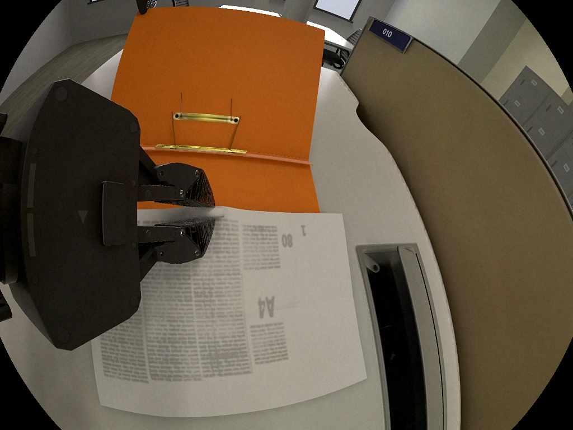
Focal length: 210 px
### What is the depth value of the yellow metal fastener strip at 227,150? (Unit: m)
Close to 0.284 meters.

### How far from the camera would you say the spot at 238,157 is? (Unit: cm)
30.1 centimeters or so.

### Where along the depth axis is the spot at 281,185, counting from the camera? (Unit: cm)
29.7 centimeters from the camera.

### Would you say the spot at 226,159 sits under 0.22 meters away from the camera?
Nope.

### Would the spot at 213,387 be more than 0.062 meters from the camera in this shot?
Yep.

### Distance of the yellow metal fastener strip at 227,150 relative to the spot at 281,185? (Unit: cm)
Around 9.1 centimeters, point to point.

